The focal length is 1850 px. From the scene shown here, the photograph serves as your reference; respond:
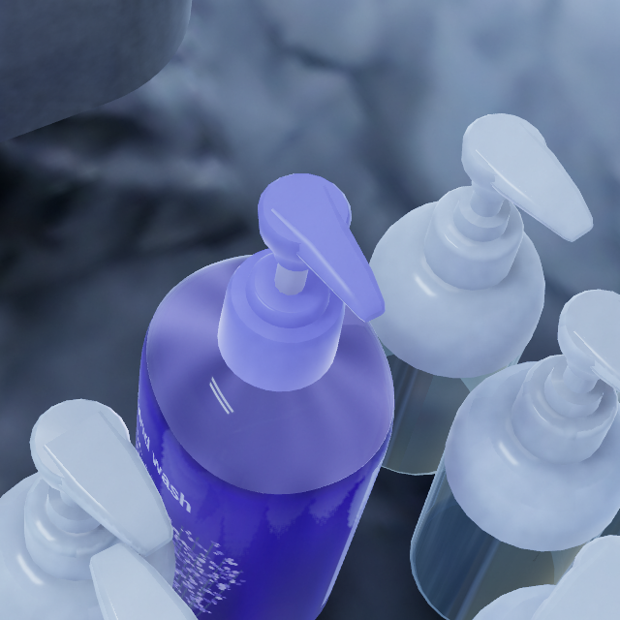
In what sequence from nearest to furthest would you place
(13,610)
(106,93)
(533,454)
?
(13,610) → (533,454) → (106,93)

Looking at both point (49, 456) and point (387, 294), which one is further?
point (387, 294)

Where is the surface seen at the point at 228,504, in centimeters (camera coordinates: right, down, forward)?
(-2.1, 5.0, 48.0)

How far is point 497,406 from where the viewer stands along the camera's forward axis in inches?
20.66

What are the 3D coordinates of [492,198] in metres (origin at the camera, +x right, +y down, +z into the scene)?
(0.051, -0.031, 0.514)

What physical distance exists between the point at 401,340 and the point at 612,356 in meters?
0.094

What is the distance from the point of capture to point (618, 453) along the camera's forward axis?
0.523 metres

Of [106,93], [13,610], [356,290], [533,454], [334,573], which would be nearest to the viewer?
[356,290]

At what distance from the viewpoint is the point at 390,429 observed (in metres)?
0.490

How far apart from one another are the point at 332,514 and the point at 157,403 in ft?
0.183

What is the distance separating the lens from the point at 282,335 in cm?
45.1

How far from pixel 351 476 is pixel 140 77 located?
7.24 inches

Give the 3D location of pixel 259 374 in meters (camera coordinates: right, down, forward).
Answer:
(-0.013, 0.016, 0.463)

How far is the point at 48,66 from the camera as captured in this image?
0.569 m

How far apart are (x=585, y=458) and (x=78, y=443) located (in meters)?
0.153

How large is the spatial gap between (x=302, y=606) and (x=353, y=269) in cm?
16.5

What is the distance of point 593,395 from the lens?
1.639 ft

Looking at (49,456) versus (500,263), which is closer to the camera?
(49,456)

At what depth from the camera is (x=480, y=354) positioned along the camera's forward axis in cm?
54.8

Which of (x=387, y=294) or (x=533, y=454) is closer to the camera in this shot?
(x=533, y=454)

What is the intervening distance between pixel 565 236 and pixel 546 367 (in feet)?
0.130

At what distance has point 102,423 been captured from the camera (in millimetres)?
444

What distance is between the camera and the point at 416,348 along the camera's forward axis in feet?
1.805
